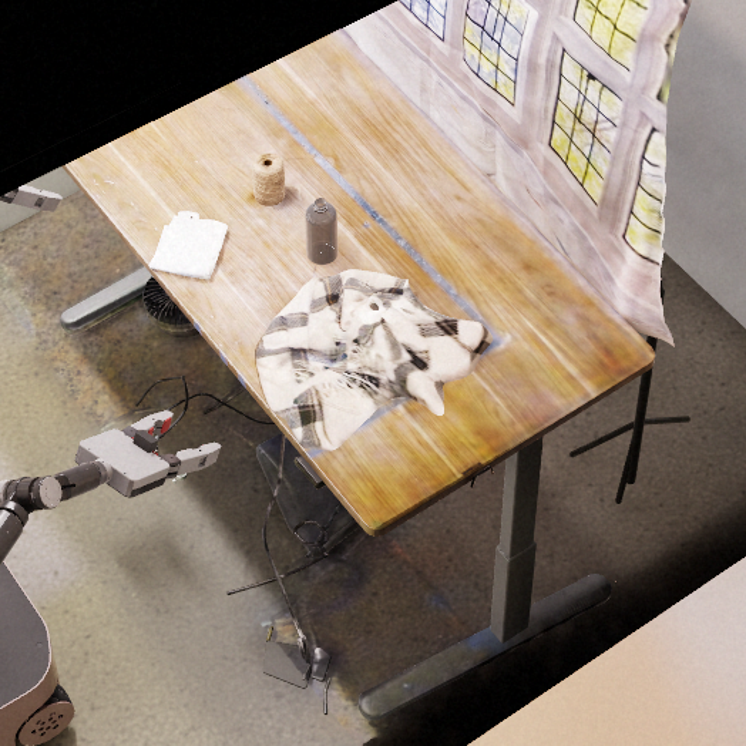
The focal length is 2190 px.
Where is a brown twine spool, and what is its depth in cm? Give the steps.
Location: (272, 172)
Edges: (266, 152), (270, 206)
Apparent size = √((270 - 266)² + (206 - 152)²) = 54 px
Real size ≈ 12.0 cm
Depth = focal length · real size / apparent size = 2190 · 12.0 / 54 = 486.7 cm
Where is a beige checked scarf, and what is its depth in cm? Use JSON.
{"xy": [338, 342], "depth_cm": 450.7}
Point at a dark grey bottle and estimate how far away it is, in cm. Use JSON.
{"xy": [323, 237], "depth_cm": 458.9}
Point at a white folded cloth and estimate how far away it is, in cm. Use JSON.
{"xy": [197, 251], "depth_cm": 466.2}
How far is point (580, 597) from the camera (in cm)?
513.3
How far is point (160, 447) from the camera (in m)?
5.412
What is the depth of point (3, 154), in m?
2.697
